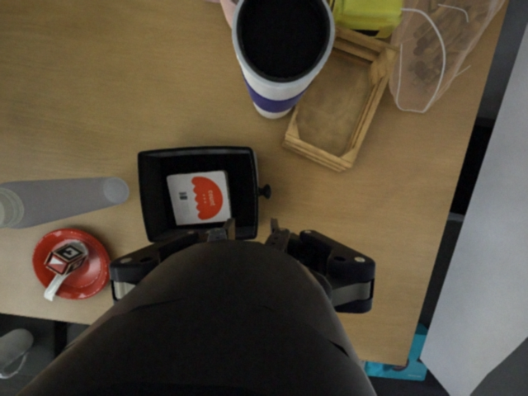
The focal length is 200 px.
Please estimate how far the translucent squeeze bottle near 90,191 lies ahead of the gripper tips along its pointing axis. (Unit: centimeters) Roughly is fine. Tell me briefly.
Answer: Roughly 7 cm.
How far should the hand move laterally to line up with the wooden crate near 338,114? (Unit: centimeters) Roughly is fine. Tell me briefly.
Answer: Approximately 14 cm to the right.
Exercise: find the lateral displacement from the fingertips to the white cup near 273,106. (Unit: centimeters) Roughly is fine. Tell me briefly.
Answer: Probably 2 cm to the right.
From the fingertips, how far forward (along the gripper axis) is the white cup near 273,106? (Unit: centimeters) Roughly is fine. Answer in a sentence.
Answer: That'd be 7 cm.
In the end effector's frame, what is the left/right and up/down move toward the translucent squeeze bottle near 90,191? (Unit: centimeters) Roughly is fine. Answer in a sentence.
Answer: It's 22 cm to the left and 3 cm up in the gripper's frame.
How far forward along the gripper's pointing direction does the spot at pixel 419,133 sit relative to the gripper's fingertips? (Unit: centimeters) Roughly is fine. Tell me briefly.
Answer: Approximately 16 cm.
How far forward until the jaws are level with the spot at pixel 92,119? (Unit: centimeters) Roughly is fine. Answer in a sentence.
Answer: The spot at pixel 92,119 is 16 cm ahead.
